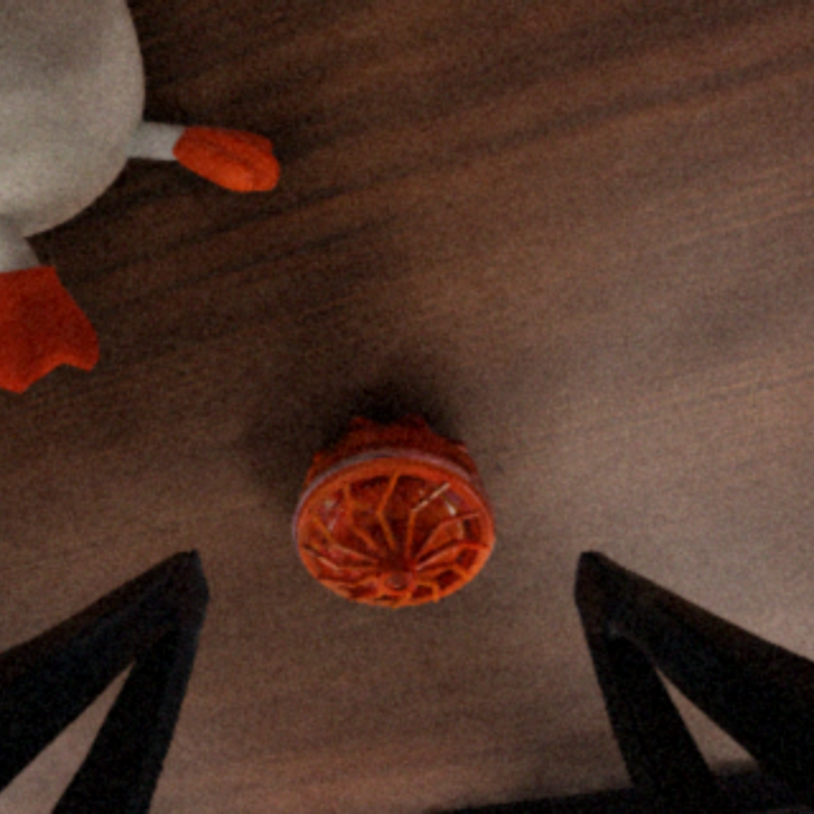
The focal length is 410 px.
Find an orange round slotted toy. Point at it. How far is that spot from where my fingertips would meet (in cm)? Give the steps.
Where the fingertips would meet: at (388, 573), depth ~ 9.3 cm
Orange round slotted toy: at (415, 487), depth ~ 9.8 cm
Forward = object depth - fingertip depth = 9.8 - 9.3 = 0.5 cm
Right of the fingertips ~ 0.7 cm
Down from the fingertips ~ -1.8 cm
Straight-line distance = sqrt(forward**2 + right**2 + down**2) = sqrt(0.5**2 + 0.7**2 + (-1.8)**2) = 2.0 cm
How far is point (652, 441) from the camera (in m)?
0.119
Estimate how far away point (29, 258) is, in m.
0.062
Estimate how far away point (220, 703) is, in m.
0.189
